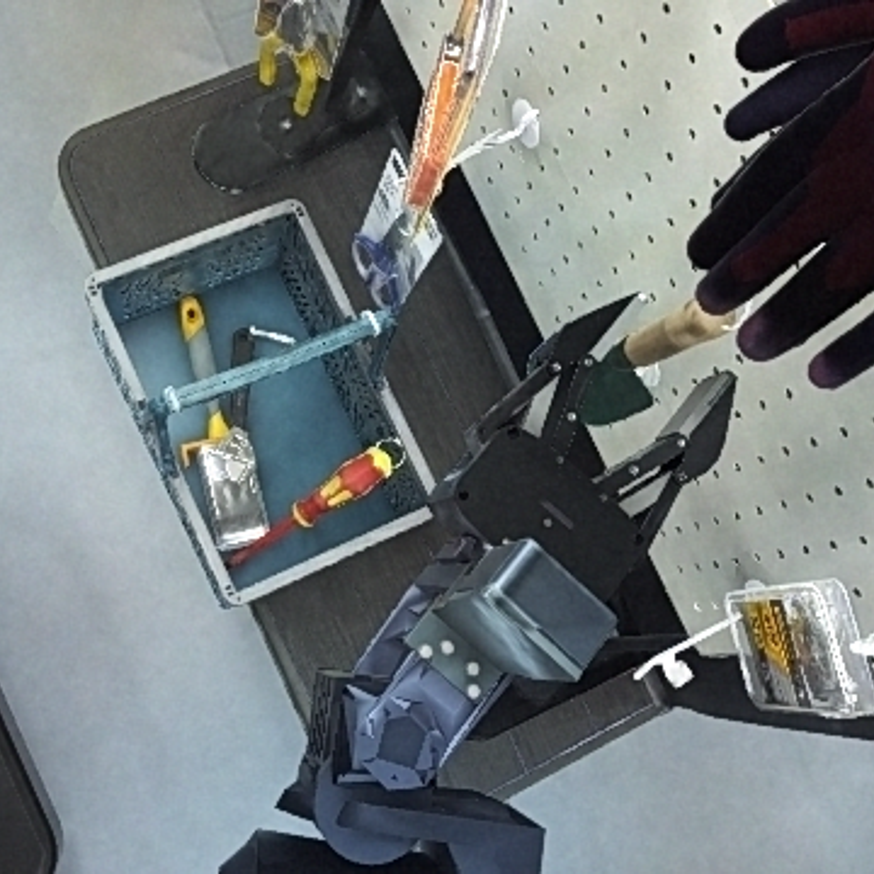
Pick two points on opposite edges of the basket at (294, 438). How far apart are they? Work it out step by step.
True size ≈ 29.8 cm
Edge pixels: (201, 233), (349, 555)
Size in the image = √((349 − 201)² + (555 − 233)²) = 354 px
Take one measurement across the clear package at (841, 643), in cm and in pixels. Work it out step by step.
True size ≈ 6.2 cm
Edge pixels: (834, 578), (851, 718)
Size in the image = √((851 − 834)² + (718 − 578)²) = 141 px
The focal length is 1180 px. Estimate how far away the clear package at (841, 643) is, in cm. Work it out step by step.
Depth = focal length × true size ÷ size in the image = 1180 × 6.2 ÷ 141 = 51.9 cm
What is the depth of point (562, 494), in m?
0.496
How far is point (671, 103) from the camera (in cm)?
62.5
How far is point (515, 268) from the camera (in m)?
0.901
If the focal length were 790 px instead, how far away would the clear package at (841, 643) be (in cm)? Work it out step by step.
Depth = focal length × true size ÷ size in the image = 790 × 6.2 ÷ 141 = 34.7 cm
